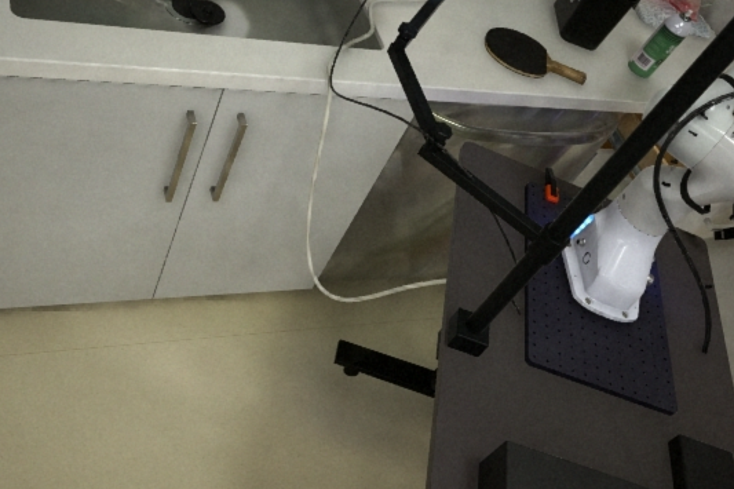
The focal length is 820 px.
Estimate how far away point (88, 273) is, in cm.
186.2
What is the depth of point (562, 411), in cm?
138.5
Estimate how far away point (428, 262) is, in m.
2.359
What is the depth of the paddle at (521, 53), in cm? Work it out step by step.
Actual size ≈ 25.5 cm
Edge pixels: (485, 35), (582, 84)
Size in the image = sqrt((582 - 485)^2 + (84 - 35)^2) = 109 px
Depth = focal length * actual size / size in the image = 820 * 25.5 / 109 = 191.8 cm
